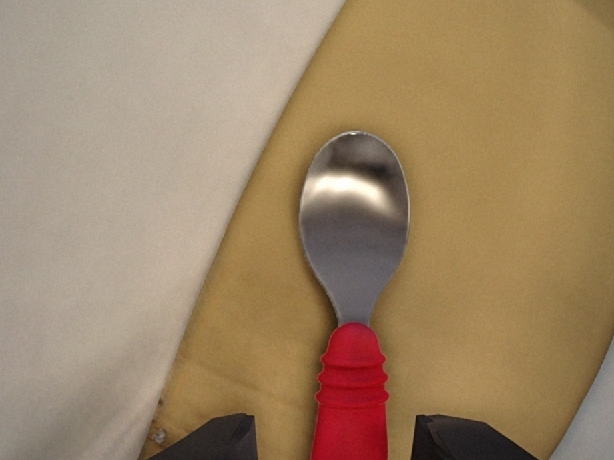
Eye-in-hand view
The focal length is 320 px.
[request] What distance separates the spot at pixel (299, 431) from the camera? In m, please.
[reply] 0.085
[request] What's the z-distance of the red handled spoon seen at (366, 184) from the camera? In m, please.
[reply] 0.084
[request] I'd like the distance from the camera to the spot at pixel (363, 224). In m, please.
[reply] 0.086
